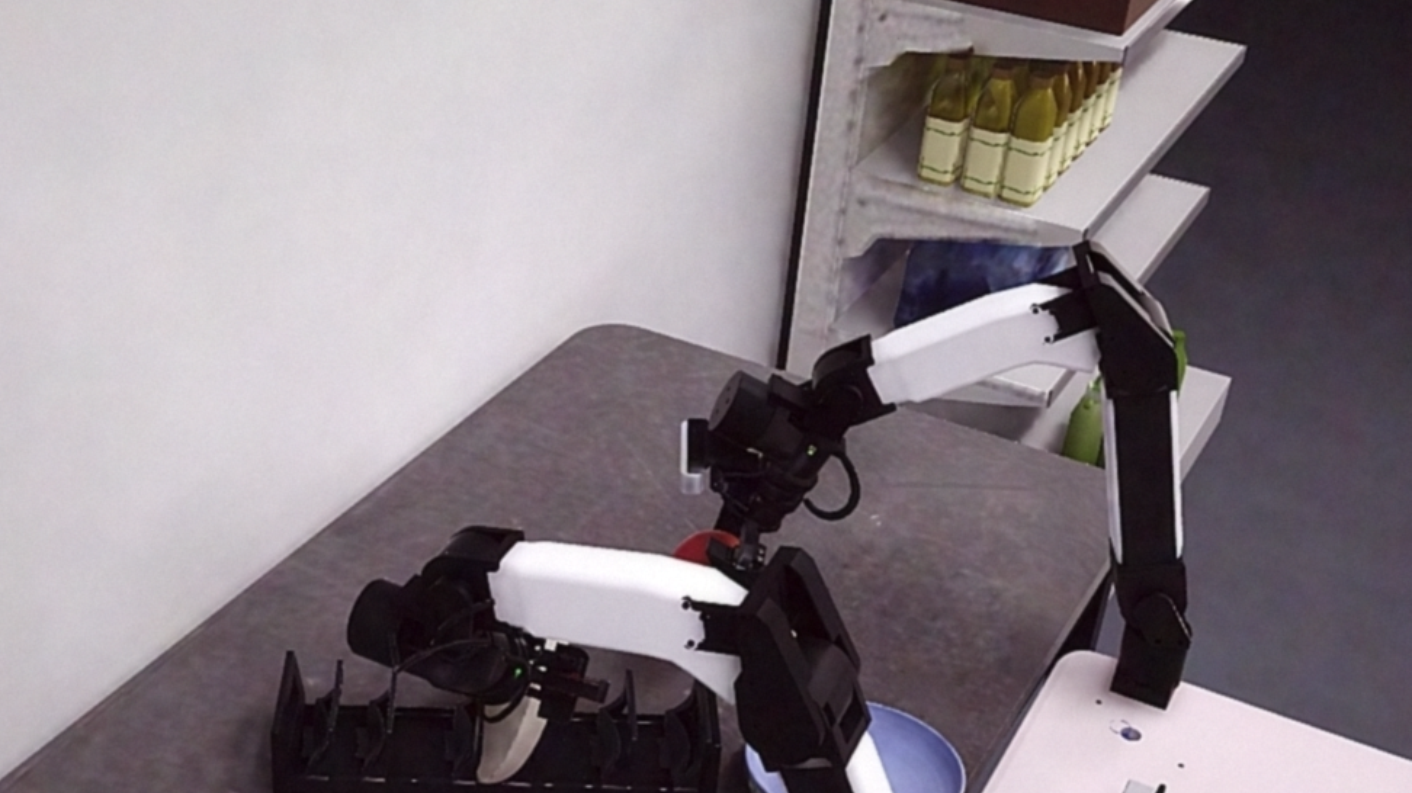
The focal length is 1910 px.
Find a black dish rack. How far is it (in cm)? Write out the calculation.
Position in the image: (368, 742)
Edge pixels: (271, 723), (721, 742)
Span in pixels = sqrt((721 - 271)^2 + (742 - 723)^2) = 450 px
Real span: about 40.8 cm
Distance from the camera = focal length * real span / span in pixels = 1910 * 40.8 / 450 = 173.2 cm
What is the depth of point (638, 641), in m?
1.297
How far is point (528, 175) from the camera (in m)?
2.244
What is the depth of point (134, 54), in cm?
159.0
